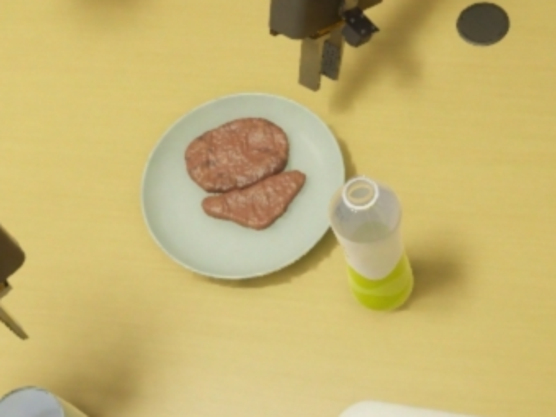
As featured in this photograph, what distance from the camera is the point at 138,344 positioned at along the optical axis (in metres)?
1.193

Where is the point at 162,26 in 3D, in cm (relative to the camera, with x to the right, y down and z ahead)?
(-13.5, -21.2, 136.3)

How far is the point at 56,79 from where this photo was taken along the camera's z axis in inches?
53.38

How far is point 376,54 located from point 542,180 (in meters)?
0.236

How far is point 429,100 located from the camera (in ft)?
4.133

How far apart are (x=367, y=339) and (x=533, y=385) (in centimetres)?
16.5

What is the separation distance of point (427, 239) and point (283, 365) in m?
0.195

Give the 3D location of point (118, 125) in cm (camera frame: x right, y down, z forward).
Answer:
(-18.0, -9.4, 131.3)

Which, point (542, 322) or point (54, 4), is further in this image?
point (54, 4)

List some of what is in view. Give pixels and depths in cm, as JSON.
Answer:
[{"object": "pale green plate", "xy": [185, 228], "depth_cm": 123.5}, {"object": "brown triangular food slice", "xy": [267, 195], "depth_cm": 122.2}, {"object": "tea bottle", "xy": [388, 270], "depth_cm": 108.3}, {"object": "brown oval food slice", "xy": [213, 151], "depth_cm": 125.3}]

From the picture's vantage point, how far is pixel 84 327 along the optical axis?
3.972 feet

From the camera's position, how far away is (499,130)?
1.230 m

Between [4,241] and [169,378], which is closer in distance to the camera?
[4,241]

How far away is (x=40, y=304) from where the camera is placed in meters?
1.231

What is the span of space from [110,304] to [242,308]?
0.142 m

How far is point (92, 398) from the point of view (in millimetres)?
1175

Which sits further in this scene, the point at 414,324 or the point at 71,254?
the point at 71,254

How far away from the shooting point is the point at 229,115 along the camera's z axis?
4.186ft
